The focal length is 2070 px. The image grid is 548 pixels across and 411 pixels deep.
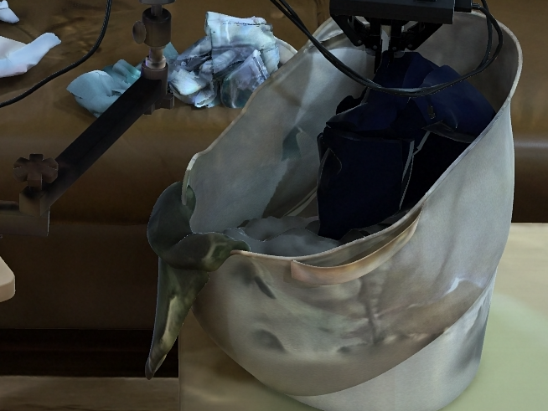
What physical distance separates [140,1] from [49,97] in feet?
3.75

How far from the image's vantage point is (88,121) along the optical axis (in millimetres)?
2959

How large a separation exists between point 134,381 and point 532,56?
0.79m

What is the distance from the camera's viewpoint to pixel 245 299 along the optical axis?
230.2cm

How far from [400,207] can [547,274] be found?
34.1 cm

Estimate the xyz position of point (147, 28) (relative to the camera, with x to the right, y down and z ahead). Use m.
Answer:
(-0.116, -0.162, 1.886)

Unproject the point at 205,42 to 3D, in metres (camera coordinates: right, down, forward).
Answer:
(-0.100, -0.238, 3.015)

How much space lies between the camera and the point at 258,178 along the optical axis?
247.2 centimetres

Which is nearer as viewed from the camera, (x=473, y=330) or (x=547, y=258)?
(x=473, y=330)

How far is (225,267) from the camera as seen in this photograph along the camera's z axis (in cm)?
225.4

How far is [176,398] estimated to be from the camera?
316.0 centimetres

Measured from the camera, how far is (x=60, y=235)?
300.9 centimetres

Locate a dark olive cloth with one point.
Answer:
(180,245)

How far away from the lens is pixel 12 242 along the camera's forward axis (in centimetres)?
301.3

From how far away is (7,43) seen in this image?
119.64 inches

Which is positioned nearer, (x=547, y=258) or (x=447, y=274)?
(x=447, y=274)

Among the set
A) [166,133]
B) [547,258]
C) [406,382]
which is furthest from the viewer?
[166,133]

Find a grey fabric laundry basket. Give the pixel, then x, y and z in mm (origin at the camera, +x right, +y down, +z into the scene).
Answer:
(312, 337), at (44, 150, 2339)

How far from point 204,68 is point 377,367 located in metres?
0.73
